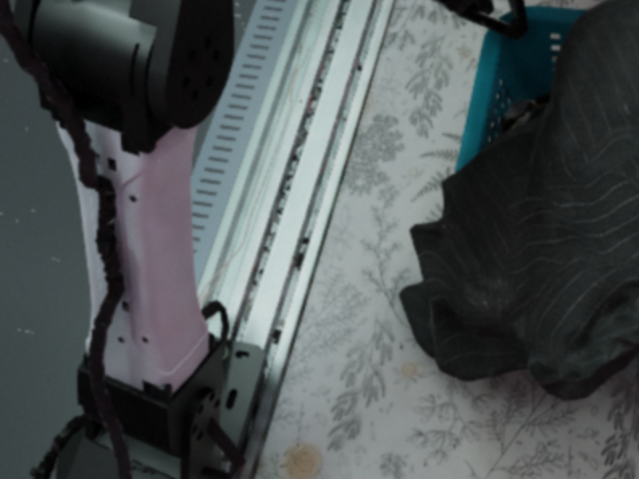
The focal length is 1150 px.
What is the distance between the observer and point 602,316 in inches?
28.63

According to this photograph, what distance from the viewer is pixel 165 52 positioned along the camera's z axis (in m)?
0.543

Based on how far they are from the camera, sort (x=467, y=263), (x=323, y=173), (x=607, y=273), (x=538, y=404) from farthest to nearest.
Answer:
(x=323, y=173) > (x=538, y=404) > (x=467, y=263) > (x=607, y=273)

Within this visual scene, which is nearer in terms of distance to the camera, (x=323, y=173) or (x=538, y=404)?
(x=538, y=404)

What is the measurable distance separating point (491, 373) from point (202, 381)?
19.3 centimetres

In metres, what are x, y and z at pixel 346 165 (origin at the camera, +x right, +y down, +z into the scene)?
(0.023, -0.063, 0.970)

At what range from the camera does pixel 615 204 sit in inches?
28.60

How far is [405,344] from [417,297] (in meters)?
0.037

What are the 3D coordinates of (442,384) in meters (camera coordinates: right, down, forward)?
(0.093, 0.109, 0.864)

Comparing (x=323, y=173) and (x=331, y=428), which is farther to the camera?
(x=323, y=173)

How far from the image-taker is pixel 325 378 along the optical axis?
0.884 metres

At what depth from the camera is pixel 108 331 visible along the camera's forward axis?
69.4 cm

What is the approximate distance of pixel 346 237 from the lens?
935mm

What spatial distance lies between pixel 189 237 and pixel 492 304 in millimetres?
212

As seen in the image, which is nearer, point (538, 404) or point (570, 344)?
point (570, 344)

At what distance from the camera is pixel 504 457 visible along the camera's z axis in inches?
32.72

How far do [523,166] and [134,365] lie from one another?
0.953 feet

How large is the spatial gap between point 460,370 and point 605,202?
0.518 feet

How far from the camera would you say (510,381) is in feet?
2.808

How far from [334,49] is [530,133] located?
277 millimetres

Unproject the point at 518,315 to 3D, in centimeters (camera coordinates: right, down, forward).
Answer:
(13.2, 5.0, 75.3)

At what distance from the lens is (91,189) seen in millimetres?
625

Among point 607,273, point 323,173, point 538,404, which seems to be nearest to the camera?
point 607,273
